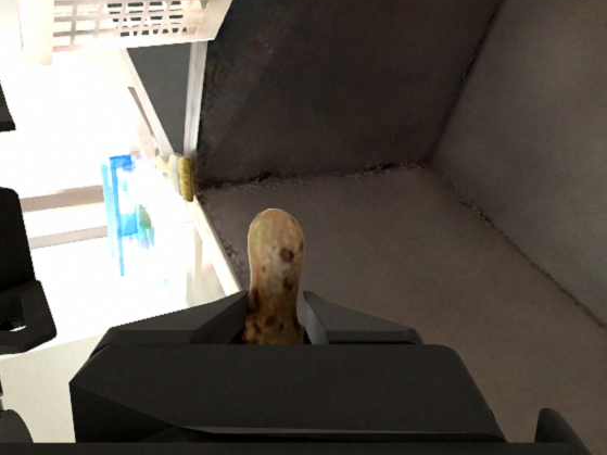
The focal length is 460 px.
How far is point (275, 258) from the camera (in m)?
0.14
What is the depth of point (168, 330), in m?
0.09
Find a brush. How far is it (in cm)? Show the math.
Position in the image: (174, 167)
Endpoints: (171, 153), (178, 193)
Apparent span = sqrt((178 - 171)^2 + (193 - 153)^2) = 41 px
Actual span: about 5.5 cm
Depth = focal length * actual span / apparent span = 460 * 5.5 / 41 = 61.7 cm
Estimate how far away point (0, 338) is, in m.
0.18
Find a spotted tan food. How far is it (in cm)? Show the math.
Position in the image: (267, 249)
Endpoints: (250, 276), (300, 277)
Apparent span = sqrt((300 - 250)^2 + (277 - 276)^2) = 50 px
Actual span: about 1.6 cm
Depth = focal length * actual span / apparent span = 460 * 1.6 / 50 = 14.7 cm
